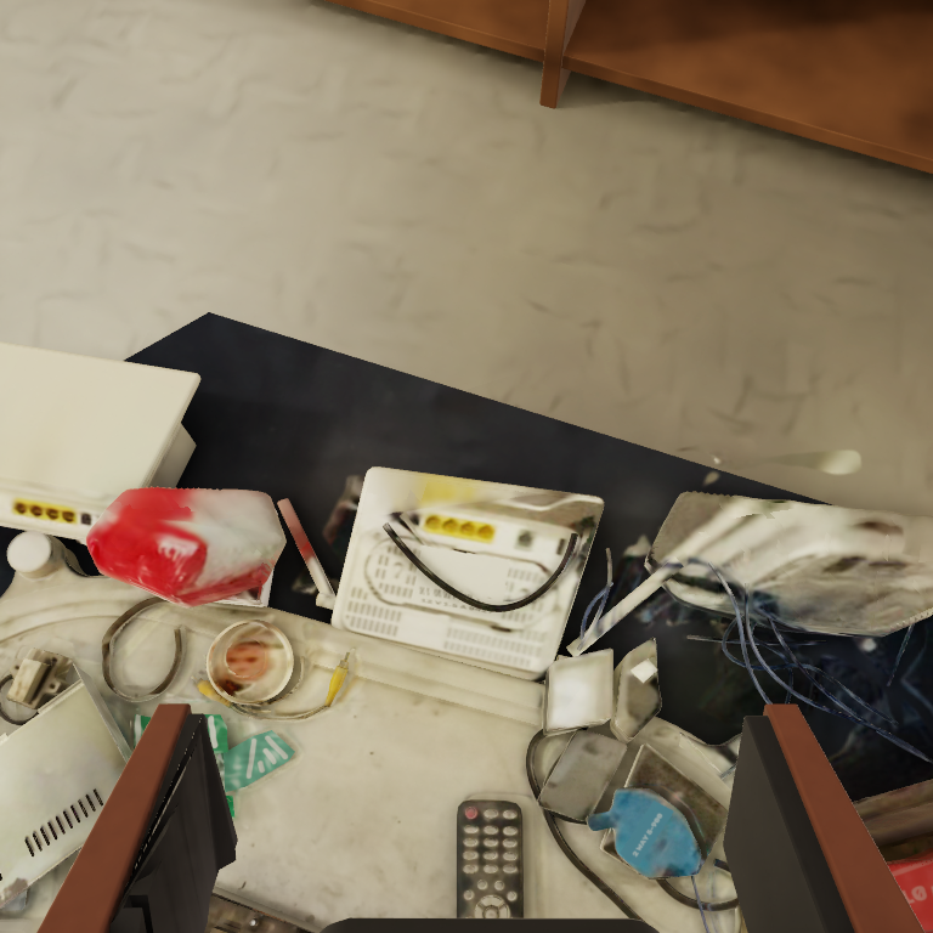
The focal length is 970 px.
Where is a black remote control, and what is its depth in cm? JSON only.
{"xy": [496, 855], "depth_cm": 79.5}
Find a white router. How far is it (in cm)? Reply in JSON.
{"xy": [461, 533], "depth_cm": 86.6}
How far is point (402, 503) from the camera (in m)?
0.870
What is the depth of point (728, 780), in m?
0.823
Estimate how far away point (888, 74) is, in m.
1.034
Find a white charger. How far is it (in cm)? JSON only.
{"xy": [564, 710], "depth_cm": 81.0}
